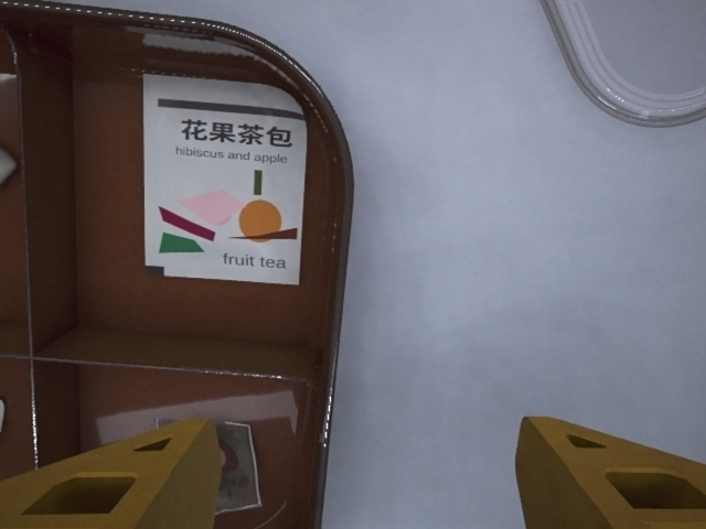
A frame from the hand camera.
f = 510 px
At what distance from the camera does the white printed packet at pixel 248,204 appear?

222 mm

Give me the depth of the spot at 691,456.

270 mm

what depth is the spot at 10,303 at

236 mm

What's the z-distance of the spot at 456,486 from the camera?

270 mm

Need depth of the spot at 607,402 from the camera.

262 mm

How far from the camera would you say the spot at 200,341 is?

235 mm

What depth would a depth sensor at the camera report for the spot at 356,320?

247 mm

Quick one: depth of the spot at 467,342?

252 mm

